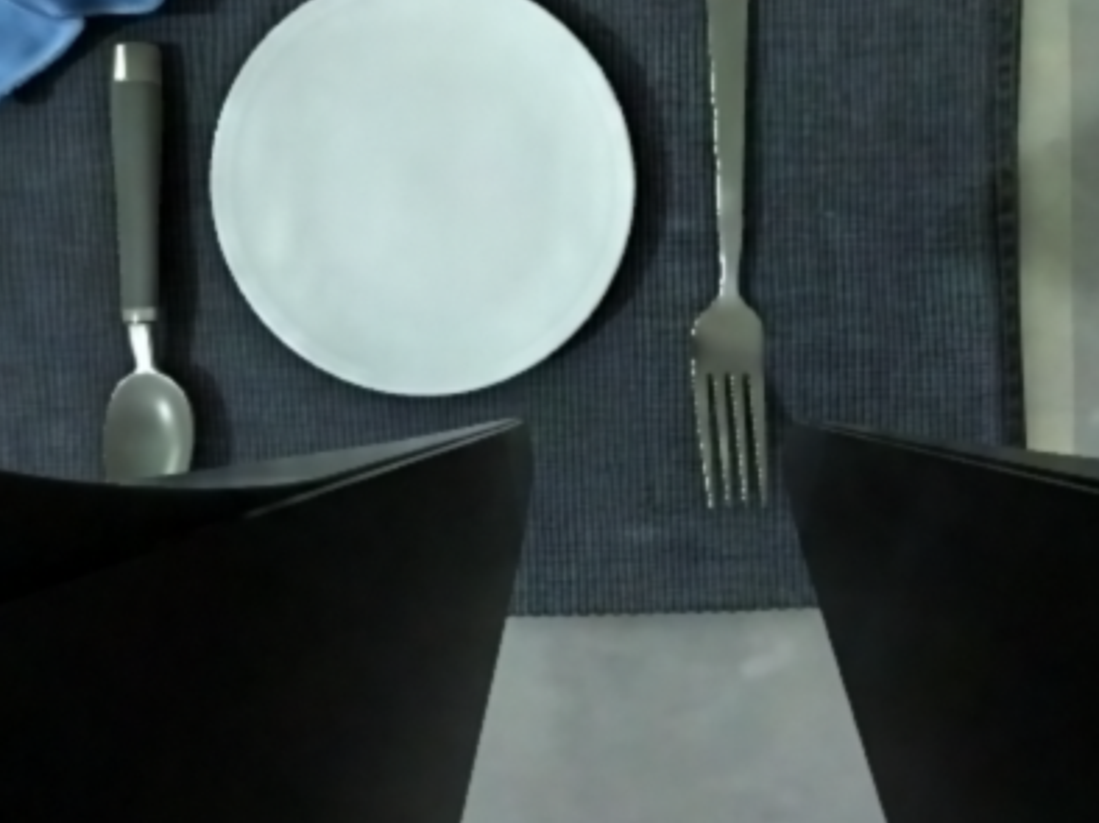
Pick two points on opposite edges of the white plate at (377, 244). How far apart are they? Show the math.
Physical size ≈ 14.0 cm
Edges: (211, 182), (635, 182)
Size in the image = 635 - 211 = 424 px
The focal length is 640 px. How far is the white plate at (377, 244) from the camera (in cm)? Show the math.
Depth = focal length · physical size / size in the image = 640 · 14.0 / 424 = 21.1 cm
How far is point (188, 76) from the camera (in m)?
0.223
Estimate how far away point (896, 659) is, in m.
0.063
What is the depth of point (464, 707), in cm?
6.7
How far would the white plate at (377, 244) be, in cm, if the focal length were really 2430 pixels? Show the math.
Depth = focal length · physical size / size in the image = 2430 · 14.0 / 424 = 80.2 cm
